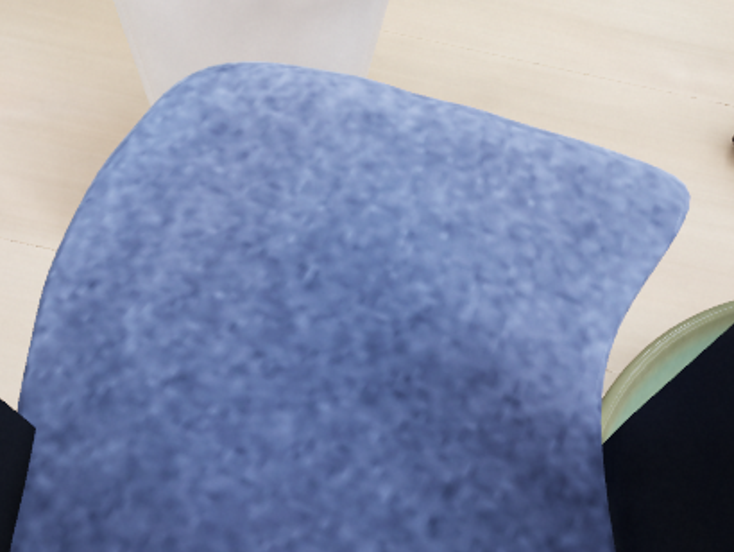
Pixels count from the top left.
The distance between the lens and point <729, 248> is 27.3 centimetres.
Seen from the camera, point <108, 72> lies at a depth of 28.3 centimetres.
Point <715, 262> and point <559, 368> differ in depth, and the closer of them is point <559, 368>.
